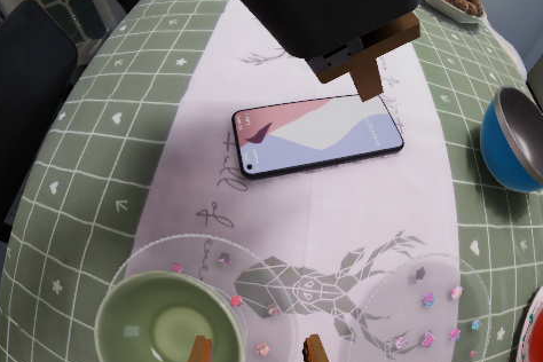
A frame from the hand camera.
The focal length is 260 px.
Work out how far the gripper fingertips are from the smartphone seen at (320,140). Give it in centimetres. 16.8 cm
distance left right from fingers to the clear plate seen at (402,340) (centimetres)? right by 11.3 cm
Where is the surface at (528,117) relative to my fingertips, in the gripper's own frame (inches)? right by 13.5 in; up by 5.2 in; forward by 4.0 in
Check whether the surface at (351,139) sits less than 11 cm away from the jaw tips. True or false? false
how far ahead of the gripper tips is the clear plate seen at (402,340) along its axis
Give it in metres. 0.026 m
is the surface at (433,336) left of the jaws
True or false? false
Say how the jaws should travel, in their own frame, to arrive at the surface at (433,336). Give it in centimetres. right by 14.5 cm; down by 5.4 cm; forward by 2.2 cm
